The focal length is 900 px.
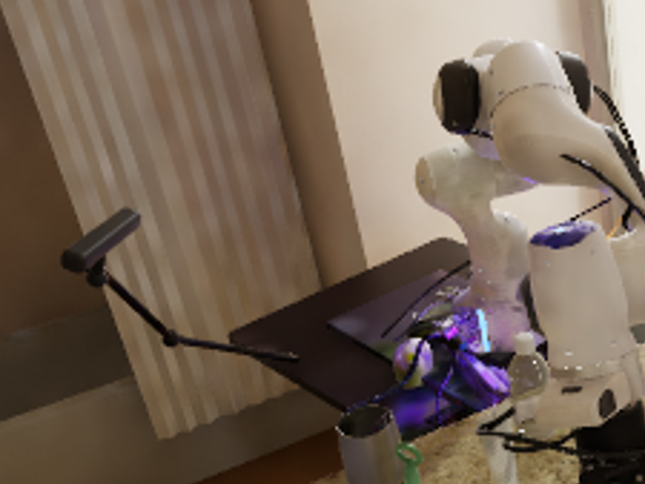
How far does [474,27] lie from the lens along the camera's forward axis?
7.541 ft

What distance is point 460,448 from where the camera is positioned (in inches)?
50.92

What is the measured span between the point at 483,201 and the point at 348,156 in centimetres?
81.9

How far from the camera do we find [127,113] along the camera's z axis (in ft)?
8.33

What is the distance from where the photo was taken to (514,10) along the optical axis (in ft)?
7.61

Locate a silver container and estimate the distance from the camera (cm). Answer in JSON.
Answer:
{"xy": [362, 451], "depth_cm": 118.9}

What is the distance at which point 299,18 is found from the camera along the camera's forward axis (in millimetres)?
2268

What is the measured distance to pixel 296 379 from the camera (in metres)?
1.85

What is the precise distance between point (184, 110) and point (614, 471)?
1950 millimetres

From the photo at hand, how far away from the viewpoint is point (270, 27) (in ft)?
8.40

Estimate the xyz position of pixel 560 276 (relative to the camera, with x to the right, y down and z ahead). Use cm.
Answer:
(22.2, 3.2, 81.4)

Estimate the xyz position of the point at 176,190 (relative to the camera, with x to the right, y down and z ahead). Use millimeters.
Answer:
(-398, -143, 2638)

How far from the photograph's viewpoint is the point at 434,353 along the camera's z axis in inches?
69.78
